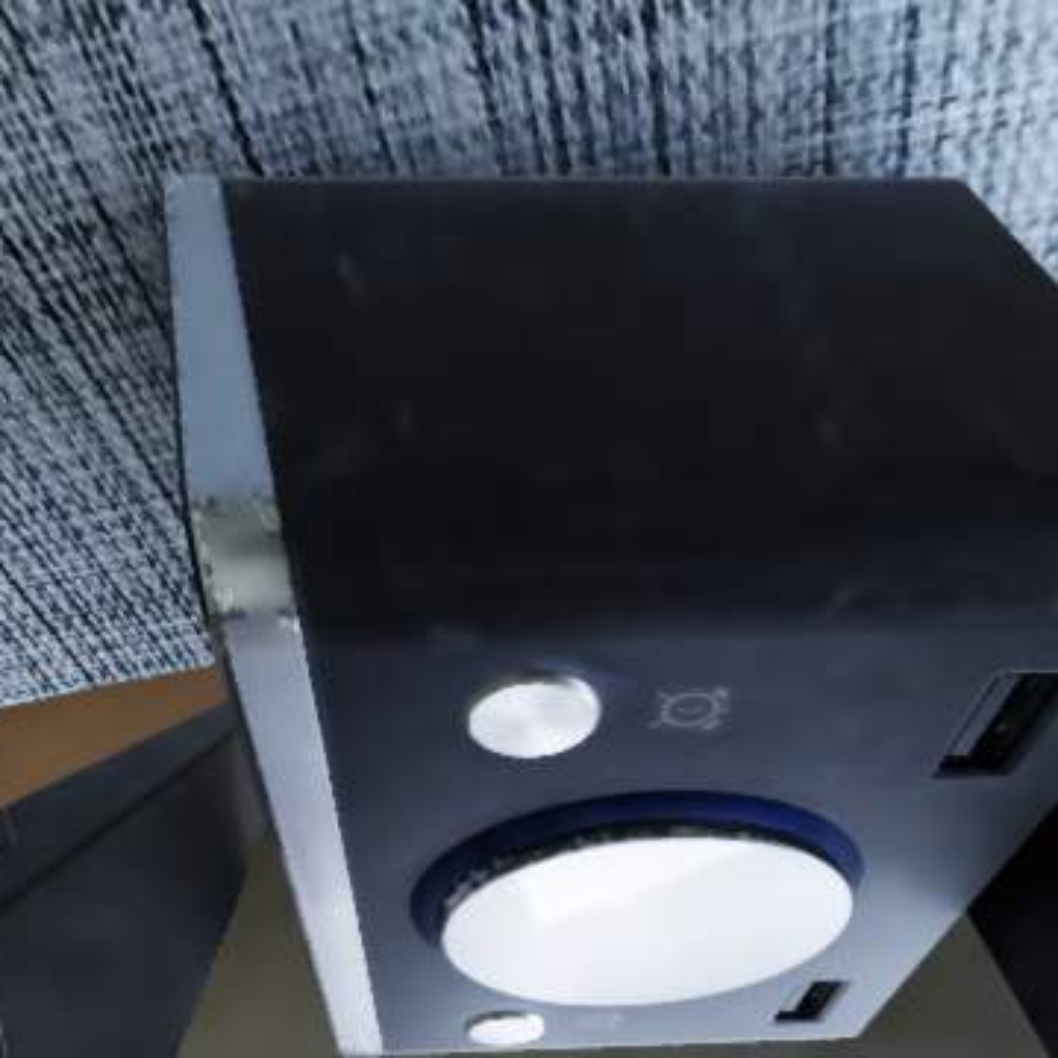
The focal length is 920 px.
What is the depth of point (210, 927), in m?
0.089
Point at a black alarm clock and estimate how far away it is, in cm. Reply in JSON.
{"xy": [789, 504], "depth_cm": 6.0}
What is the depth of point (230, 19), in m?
0.097
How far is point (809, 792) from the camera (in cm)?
7.6
